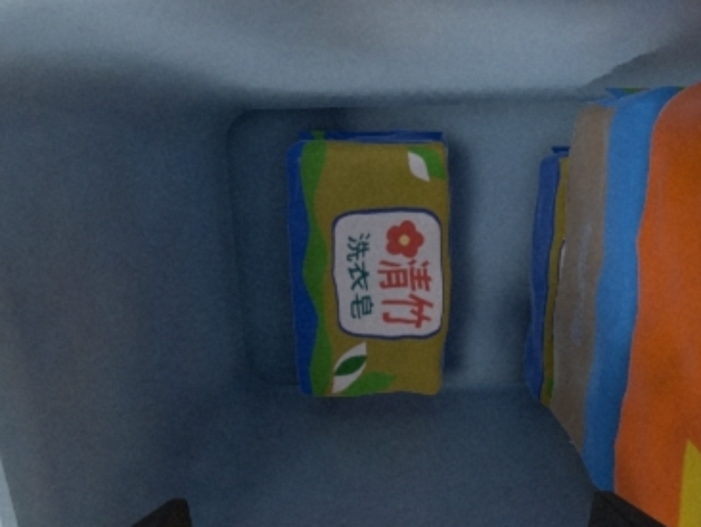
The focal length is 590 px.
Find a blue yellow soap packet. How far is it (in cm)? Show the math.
Location: (341, 242)
Endpoints: (369, 132), (369, 392)
Apparent size = 392 - 132 = 260 px
Actual size ~ 11.0 cm
Distance from the camera = focal length * actual size / apparent size = 590 * 11.0 / 260 = 25.0 cm
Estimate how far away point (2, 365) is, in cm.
12.9
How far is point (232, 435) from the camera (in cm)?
25.1
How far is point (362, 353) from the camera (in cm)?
25.6
